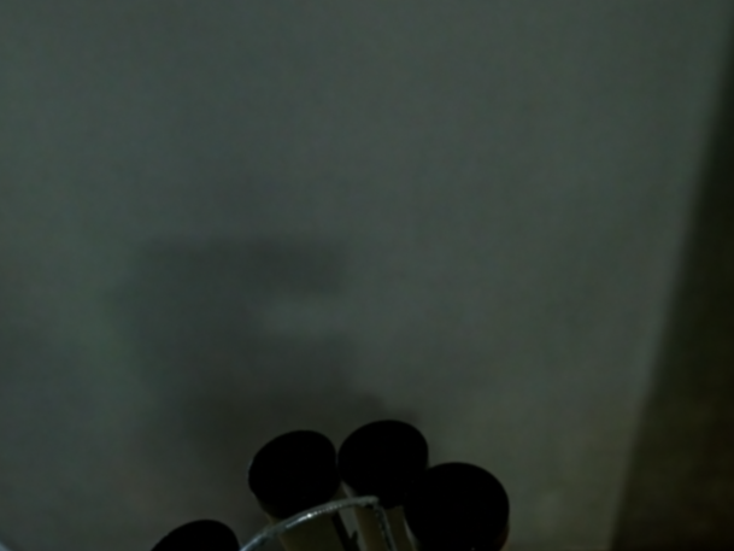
(1) Please give distance of the seasoning rack seen at <259, 540> from the surface at <709, 94>.
A) 11.6 cm B) 25.6 cm C) 56.1 cm D) 5.3 cm
Solution: B)
(2) am i right that the seasoning rack seen at <259, 540> is further from camera than the surface at <709, 94>
A) Yes B) No
Solution: B)
(3) Looking at this photo, what's the depth of the surface at <204, 408>?
A) 73.5 cm B) 34.8 cm
Solution: B)
(4) please estimate depth for the surface at <17, 281>
A) 30.1 cm B) 19.9 cm
Solution: A)
(5) How far away from the viewer does the surface at <27, 509> sit?
A) 74.2 cm B) 25.0 cm C) 43.1 cm D) 14.5 cm
Solution: C)
